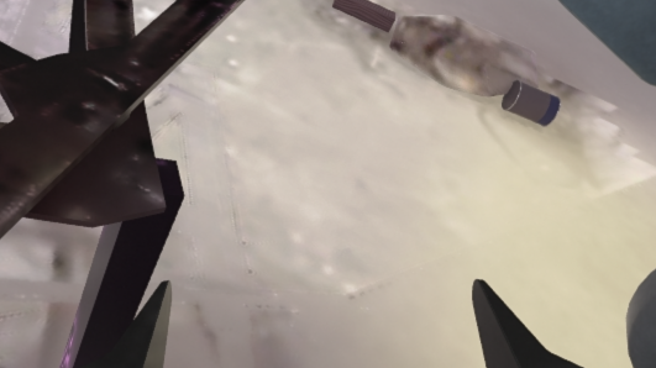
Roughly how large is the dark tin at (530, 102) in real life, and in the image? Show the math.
Real size ≈ 14.4 cm
Opposite edges: (506, 92), (557, 114)
Apparent size = √((557 − 506)² + (114 − 92)²) = 56 px
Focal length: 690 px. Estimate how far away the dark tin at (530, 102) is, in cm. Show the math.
Depth = focal length × real size / apparent size = 690 × 14.4 / 56 = 177.4 cm
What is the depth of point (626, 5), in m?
0.527
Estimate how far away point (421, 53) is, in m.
1.804
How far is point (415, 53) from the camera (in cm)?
180.8
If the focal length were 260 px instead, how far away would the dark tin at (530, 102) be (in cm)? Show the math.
Depth = focal length × real size / apparent size = 260 × 14.4 / 56 = 66.9 cm
